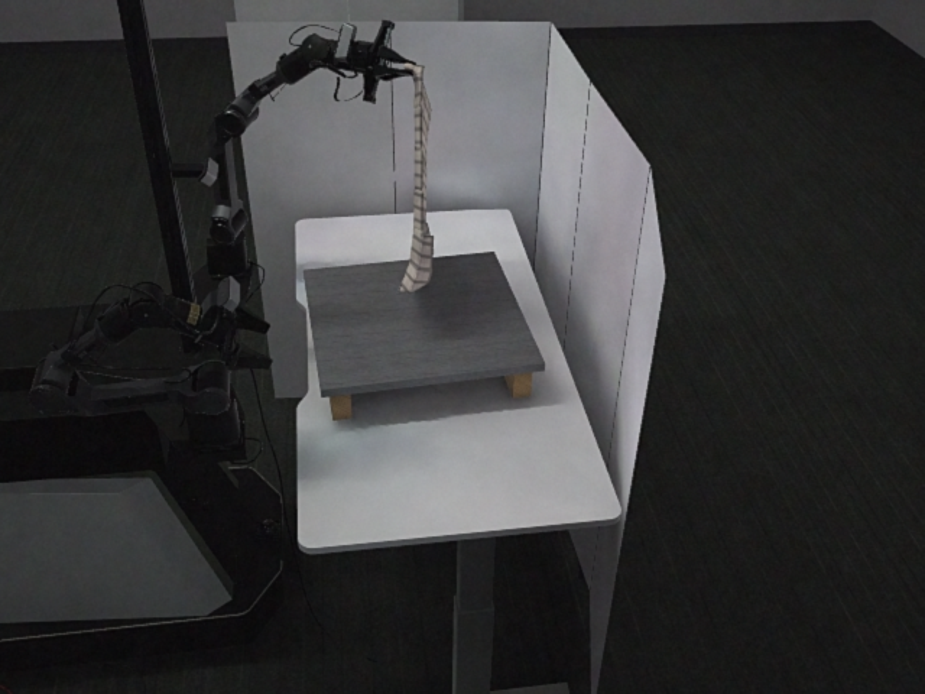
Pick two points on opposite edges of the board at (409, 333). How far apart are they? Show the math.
True size: about 46.1 cm
Edges: (313, 345), (524, 319)
Apparent size = sqrt((524 - 313)^2 + (345 - 319)^2) = 213 px
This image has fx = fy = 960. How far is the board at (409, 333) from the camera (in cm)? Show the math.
Distance = focal length * true size / apparent size = 960 * 46.1 / 213 = 207.8 cm
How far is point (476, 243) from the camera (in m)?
2.58
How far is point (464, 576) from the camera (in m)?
1.95
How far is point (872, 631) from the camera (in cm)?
248.1
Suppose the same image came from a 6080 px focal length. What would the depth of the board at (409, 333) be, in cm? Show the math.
Distance = focal length * true size / apparent size = 6080 * 46.1 / 213 = 1315.9 cm
